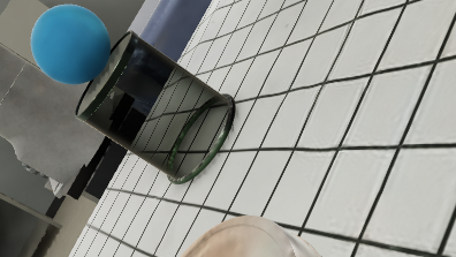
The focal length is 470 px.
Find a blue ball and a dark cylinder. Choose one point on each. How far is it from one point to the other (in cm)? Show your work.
Blue ball: at (57, 35), depth ≈ 35.2 cm
Dark cylinder: at (153, 120), depth ≈ 35.1 cm
Offset across the image ≈ 9.6 cm
Depth offset = 35.2 − 35.1 = 0.1 cm
Total distance = √(offset across the image² + depth offset²) = √(9.6² + 0.1²) = 9.6 cm
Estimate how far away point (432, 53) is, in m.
0.231
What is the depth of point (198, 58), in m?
0.530
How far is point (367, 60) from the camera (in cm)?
27.0
